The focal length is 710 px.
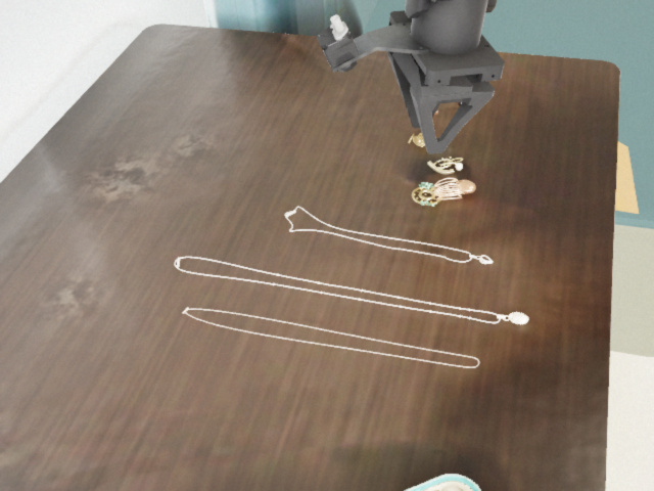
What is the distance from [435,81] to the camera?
547mm

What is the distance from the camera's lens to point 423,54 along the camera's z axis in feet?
1.831

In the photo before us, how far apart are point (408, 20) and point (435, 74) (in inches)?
3.27

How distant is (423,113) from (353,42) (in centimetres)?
8.3

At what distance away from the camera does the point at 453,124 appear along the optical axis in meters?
0.612

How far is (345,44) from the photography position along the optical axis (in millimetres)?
549

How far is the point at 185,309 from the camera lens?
2.011 feet

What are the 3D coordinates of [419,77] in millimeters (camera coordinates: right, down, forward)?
(74, -134, 564)

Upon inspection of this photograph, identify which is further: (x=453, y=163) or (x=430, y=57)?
(x=453, y=163)

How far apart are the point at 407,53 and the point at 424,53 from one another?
26mm

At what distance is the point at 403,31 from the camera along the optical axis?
0.579 metres

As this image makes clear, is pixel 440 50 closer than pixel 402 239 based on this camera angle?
Yes

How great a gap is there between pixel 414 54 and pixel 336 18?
0.069 meters

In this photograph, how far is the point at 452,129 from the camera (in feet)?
2.014

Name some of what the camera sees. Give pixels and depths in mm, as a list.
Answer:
- rose gold wire earring (441, 191): 684 mm
- silver beaded necklace (517, 319): 574 mm

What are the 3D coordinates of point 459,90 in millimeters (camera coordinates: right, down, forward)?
(106, -124, 569)

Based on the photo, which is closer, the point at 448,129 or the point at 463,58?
the point at 463,58

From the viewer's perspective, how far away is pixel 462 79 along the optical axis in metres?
0.577
